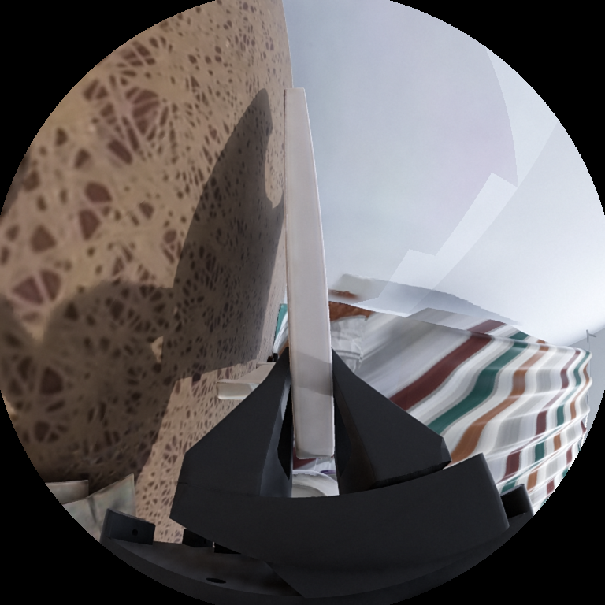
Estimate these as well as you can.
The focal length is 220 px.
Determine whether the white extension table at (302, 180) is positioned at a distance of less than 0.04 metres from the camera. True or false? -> false
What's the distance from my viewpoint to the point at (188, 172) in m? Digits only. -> 0.082
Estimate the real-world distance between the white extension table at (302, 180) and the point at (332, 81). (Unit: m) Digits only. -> 0.248
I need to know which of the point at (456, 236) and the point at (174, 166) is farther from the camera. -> point at (456, 236)
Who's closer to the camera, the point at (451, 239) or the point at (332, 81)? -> point at (332, 81)
